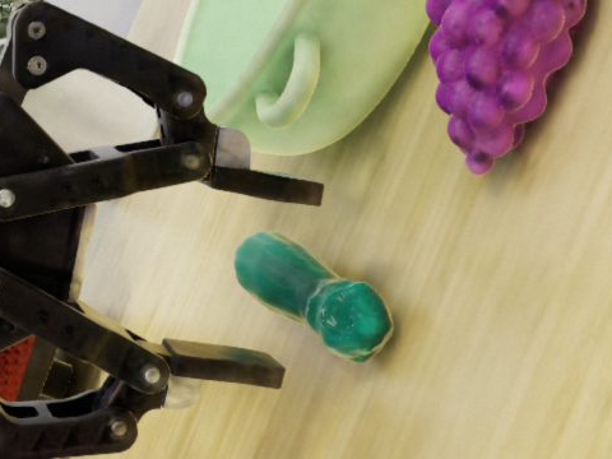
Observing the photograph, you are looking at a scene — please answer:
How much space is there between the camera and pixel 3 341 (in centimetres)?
37.4

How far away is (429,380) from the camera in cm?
37.1

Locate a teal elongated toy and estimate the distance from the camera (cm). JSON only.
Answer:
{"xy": [270, 258], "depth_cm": 44.8}

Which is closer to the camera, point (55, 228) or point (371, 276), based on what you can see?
point (55, 228)

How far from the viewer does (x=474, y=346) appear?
35.5 centimetres

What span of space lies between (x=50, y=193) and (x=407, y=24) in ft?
0.509

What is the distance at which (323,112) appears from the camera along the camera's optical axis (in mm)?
469

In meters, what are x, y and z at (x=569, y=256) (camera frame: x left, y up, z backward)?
(-0.068, -0.007, -0.331)

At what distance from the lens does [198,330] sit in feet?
1.865

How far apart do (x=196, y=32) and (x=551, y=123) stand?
0.241 meters

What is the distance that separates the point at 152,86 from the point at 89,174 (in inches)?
1.25

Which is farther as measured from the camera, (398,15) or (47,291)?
(398,15)

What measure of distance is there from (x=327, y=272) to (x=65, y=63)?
0.380ft

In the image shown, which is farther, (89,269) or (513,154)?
(89,269)

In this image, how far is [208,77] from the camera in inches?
22.02

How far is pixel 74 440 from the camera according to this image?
382 mm

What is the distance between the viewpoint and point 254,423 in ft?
1.549

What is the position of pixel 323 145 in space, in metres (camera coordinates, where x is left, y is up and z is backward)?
(-0.007, 0.032, -0.496)
